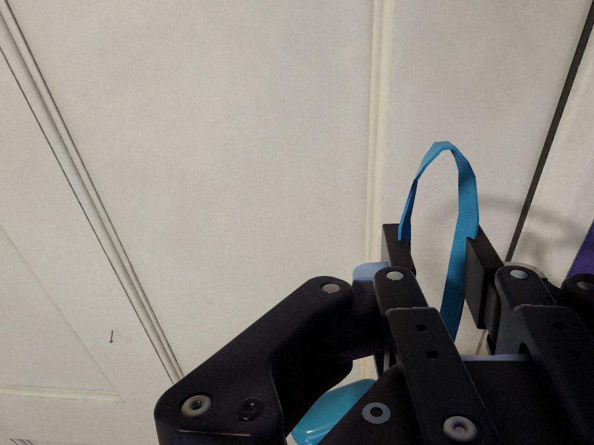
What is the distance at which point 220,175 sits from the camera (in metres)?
0.418

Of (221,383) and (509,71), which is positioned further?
(509,71)

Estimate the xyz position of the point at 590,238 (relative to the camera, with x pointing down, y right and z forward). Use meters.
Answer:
(0.015, 0.262, 0.385)

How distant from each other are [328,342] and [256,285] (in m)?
0.403

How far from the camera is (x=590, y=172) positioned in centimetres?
32.6

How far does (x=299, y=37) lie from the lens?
12.58 inches

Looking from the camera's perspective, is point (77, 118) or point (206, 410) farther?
point (77, 118)

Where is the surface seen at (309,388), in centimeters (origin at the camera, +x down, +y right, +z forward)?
(4.3, 0.4, 11.9)

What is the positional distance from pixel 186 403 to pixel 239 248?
398 mm

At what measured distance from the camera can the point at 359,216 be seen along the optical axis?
42.6cm

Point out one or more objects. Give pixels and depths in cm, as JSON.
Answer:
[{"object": "blue strip", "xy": [465, 200], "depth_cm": 15.0}]

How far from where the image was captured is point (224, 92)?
35.9 cm

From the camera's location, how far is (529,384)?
8.8 cm

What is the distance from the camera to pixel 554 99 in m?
0.307

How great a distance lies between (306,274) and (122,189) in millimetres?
200

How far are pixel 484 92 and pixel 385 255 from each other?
8.49 inches

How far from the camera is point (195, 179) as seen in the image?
42.5 cm

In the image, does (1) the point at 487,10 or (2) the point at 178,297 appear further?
(2) the point at 178,297
